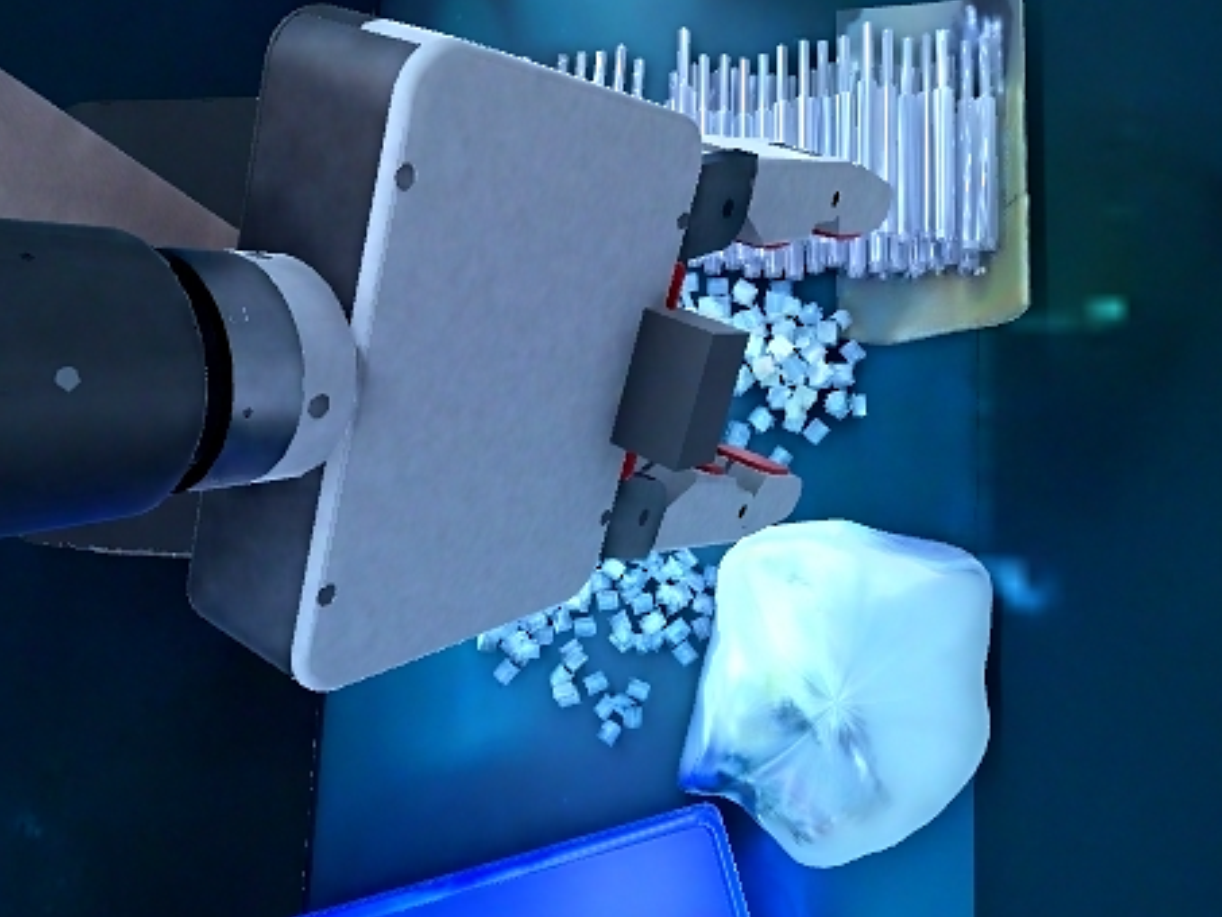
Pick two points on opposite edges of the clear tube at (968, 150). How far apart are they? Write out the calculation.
Physical span: about 13.5 cm
Edges: (968, 40), (968, 253)
Apparent span = 253 - 40 = 213 px
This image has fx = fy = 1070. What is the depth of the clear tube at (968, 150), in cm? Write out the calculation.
Distance = focal length * physical span / apparent span = 1070 * 13.5 / 213 = 67.8 cm
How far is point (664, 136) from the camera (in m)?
0.274
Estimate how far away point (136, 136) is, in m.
1.161
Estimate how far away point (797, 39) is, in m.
0.696
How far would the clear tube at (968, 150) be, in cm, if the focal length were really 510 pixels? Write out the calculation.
Distance = focal length * physical span / apparent span = 510 * 13.5 / 213 = 32.3 cm
